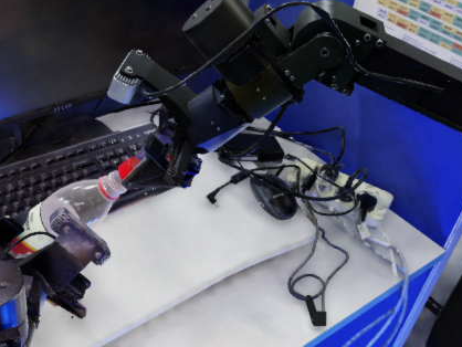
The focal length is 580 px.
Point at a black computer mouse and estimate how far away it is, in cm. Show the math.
Pixel: (283, 203)
Endpoints: (250, 189), (295, 213)
Apparent size = sqrt((295 - 250)**2 + (213 - 189)**2) = 51 px
Physical size ~ 8.8 cm
Distance from the camera = focal length * physical size / apparent size = 580 * 8.8 / 51 = 100.1 cm
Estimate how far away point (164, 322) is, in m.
0.849
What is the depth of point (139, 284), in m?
0.828
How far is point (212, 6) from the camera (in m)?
0.512
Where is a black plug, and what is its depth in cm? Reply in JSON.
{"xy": [365, 201], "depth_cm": 102.6}
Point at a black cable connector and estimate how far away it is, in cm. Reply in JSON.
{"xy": [317, 317], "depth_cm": 86.6}
